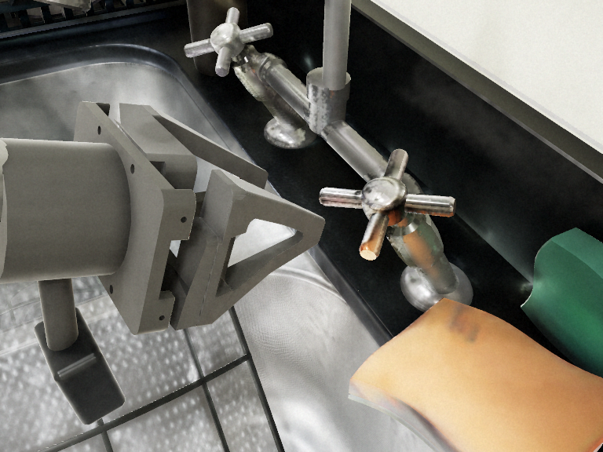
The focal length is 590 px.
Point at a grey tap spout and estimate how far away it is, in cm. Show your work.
Pixel: (333, 50)
Edge pixels: (323, 44), (348, 45)
Span in pixels = √((348 − 323)² + (45 − 44)²) = 25 px
Actual span ≈ 1.5 cm
Depth = focal length × actual span / span in pixels = 590 × 1.5 / 25 = 35.4 cm
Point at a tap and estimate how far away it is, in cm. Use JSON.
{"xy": [323, 114], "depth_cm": 38.1}
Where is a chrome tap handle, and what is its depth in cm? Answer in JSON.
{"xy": [383, 209], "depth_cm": 29.2}
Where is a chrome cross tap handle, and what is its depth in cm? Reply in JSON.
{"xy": [235, 38], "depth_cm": 42.9}
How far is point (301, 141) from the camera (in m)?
0.505
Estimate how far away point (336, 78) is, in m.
0.361
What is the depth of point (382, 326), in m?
0.370
